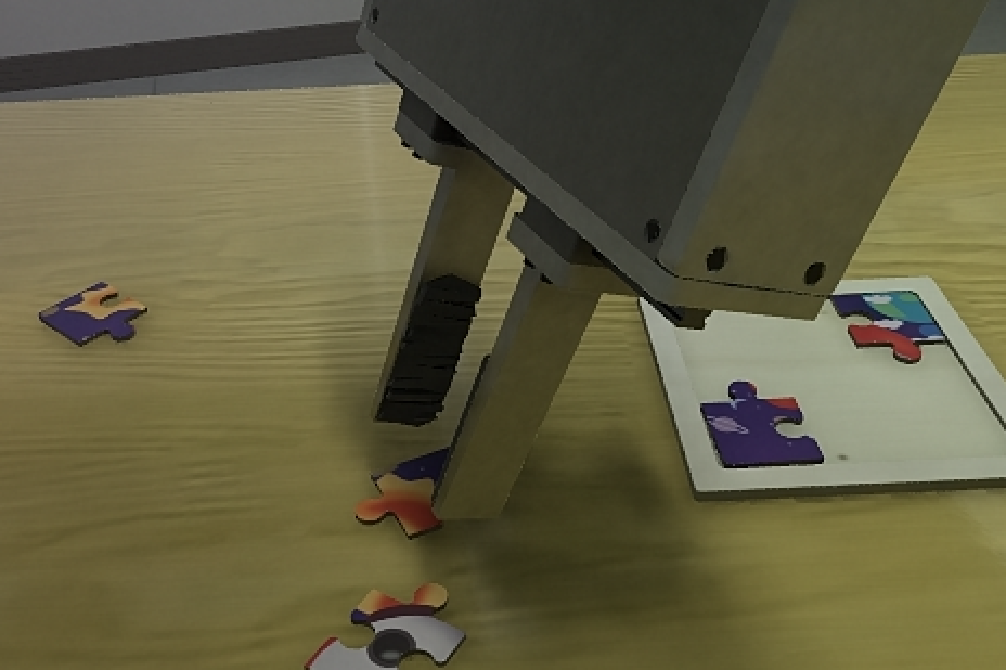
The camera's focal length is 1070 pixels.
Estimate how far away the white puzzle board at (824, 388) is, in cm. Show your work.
Actual span ≈ 11.1 cm
Opposite edges: (663, 396), (1003, 380)
Apparent span = √((1003 − 663)² + (396 − 380)²) = 340 px
Depth = focal length × actual span / apparent span = 1070 × 11.1 / 340 = 34.9 cm
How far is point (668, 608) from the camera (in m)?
0.286
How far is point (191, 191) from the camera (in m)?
0.490
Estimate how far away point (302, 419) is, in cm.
35.6
